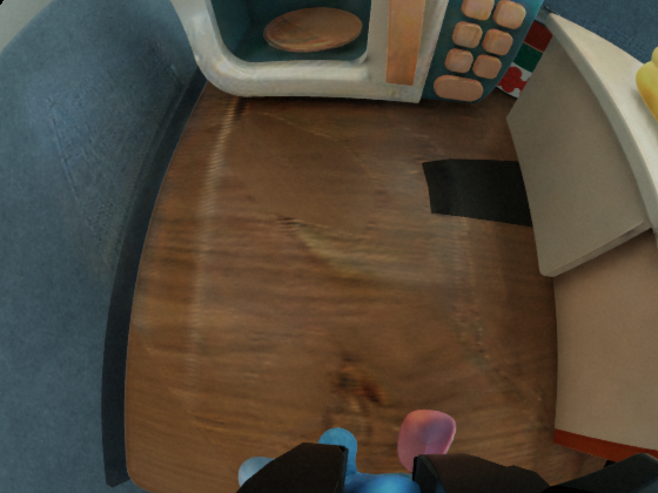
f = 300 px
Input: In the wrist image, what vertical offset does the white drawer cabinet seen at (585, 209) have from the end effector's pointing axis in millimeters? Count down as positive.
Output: -92
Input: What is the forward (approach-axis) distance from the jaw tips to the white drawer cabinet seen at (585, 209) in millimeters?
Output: 36
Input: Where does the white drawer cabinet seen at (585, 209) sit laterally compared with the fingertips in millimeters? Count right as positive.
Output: +114
